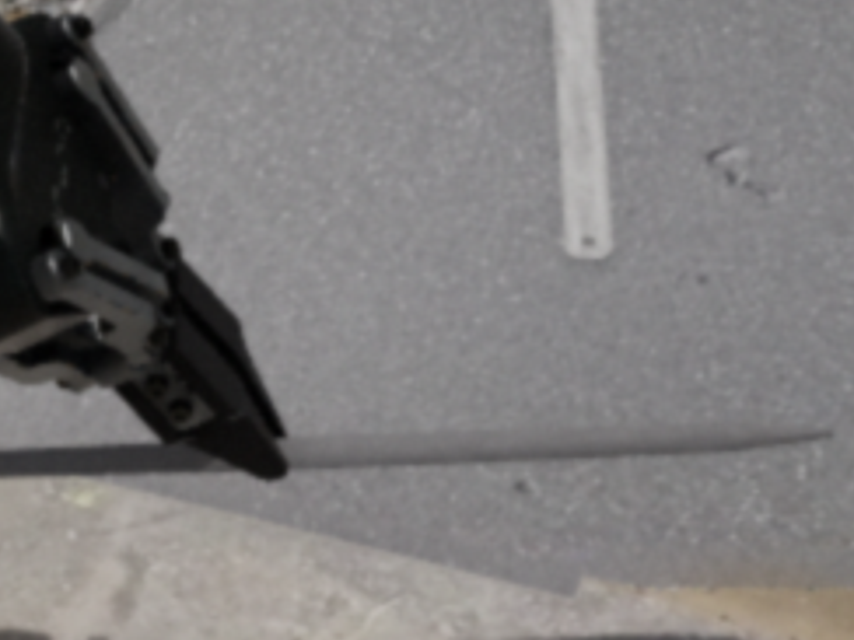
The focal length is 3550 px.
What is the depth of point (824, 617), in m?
0.887
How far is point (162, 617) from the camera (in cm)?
90.0
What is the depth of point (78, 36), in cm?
80.9
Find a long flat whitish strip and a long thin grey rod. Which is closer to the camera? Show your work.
Long flat whitish strip: at (593, 239), depth ~ 98.7 cm
Long thin grey rod: at (344, 445), depth ~ 85.1 cm
Compare the depths: 85.1 < 98.7
Closer to the camera: long thin grey rod
